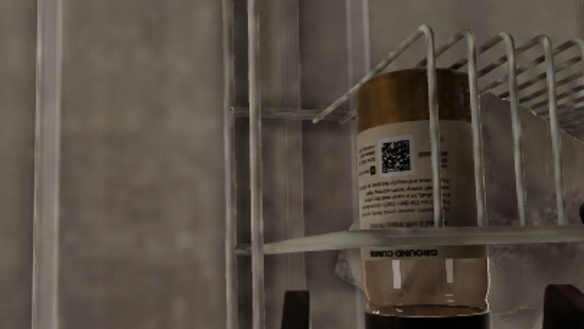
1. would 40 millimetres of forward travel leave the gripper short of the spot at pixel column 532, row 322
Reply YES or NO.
YES.
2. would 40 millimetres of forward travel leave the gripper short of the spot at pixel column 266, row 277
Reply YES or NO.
YES.
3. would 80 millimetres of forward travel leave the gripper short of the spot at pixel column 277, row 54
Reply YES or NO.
YES.
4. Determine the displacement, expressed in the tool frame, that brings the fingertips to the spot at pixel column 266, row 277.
54 millimetres left; 25 millimetres down; 88 millimetres forward.
